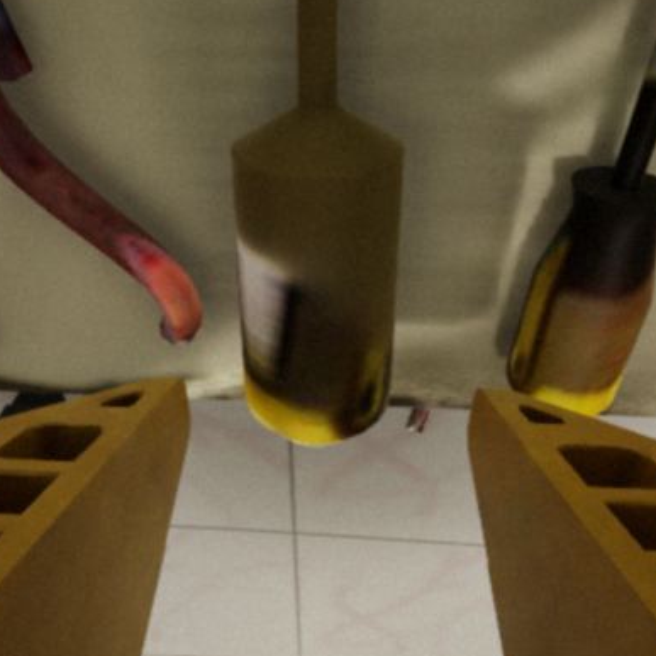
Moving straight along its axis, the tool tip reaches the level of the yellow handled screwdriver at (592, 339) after 0.03 m.
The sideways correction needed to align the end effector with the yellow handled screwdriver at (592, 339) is 0.06 m right.
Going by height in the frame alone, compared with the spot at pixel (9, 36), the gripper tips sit lower.
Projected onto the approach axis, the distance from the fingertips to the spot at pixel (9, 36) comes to 0.05 m.
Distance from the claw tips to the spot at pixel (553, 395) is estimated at 0.07 m.
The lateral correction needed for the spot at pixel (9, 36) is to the left.
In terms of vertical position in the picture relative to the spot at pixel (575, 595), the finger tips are further up.
